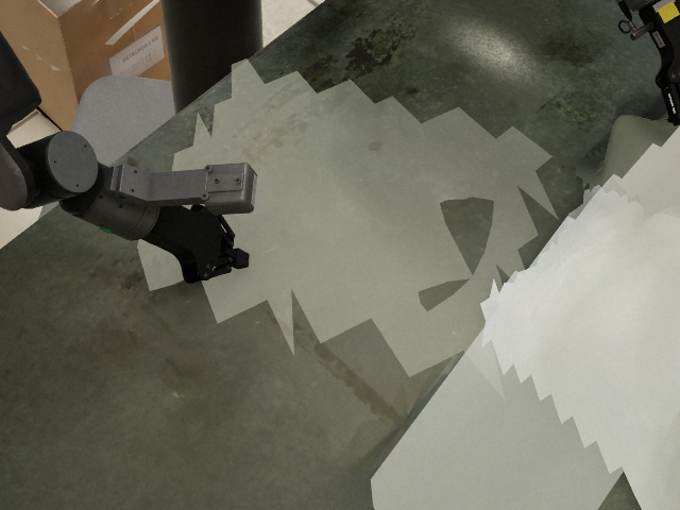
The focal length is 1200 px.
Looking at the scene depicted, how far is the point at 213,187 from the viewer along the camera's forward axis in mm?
1121

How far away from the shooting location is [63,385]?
122.8cm

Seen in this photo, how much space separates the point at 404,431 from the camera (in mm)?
1207

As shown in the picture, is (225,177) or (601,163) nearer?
(225,177)

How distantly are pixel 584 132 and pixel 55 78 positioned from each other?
107.3 cm

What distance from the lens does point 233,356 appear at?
49.25 inches

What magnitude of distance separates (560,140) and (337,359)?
0.399 meters

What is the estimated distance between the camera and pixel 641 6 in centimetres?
127.9

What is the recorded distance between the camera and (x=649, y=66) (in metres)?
1.494

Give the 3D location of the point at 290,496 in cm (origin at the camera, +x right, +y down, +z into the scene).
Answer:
(-4.8, 23.5, 116.6)

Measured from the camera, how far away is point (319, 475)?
46.42 inches

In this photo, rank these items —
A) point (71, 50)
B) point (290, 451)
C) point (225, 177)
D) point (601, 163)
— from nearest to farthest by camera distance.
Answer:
point (225, 177)
point (290, 451)
point (601, 163)
point (71, 50)

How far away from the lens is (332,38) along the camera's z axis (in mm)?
1507

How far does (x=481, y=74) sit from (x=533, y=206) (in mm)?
206

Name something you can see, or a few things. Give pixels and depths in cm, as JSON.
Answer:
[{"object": "grey-green jagged sheet", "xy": [339, 181], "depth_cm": 137.7}]

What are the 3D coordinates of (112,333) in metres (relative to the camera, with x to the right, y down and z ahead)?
(-0.239, 0.082, 1.263)

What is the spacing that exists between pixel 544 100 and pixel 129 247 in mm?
530

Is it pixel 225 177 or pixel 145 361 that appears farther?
pixel 145 361
